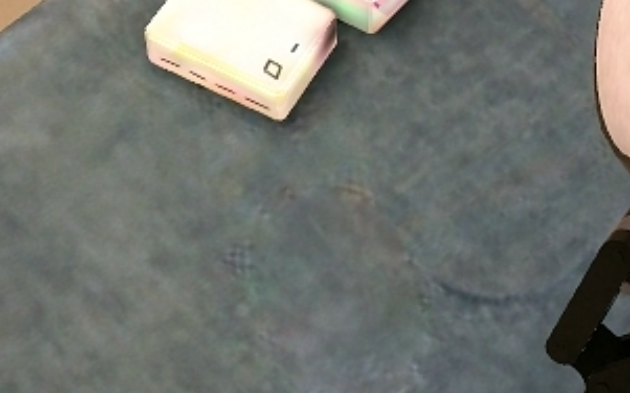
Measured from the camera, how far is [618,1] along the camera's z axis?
0.49 m

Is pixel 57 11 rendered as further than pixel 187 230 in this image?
Yes

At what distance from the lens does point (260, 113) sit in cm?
92.8

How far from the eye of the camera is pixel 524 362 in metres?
0.86

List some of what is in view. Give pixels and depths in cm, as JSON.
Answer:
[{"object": "small white box", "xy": [260, 63], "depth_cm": 91.1}]

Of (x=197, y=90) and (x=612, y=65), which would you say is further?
(x=197, y=90)

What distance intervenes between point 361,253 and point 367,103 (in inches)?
3.04

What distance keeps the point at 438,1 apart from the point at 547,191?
4.40 inches

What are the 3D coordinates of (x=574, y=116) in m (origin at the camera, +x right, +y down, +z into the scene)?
(0.114, -0.036, 0.924)

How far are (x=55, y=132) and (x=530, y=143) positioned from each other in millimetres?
209

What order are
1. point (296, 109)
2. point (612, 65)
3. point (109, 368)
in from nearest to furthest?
point (612, 65)
point (109, 368)
point (296, 109)

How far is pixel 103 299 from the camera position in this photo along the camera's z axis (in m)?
0.88

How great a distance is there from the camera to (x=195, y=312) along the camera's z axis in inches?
34.48

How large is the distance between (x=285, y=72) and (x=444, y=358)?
0.14 m

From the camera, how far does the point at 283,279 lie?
2.898ft

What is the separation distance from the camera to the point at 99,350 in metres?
0.87

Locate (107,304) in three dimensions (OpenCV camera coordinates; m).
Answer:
(-0.087, 0.045, 0.879)

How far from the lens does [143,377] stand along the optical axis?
0.86 m
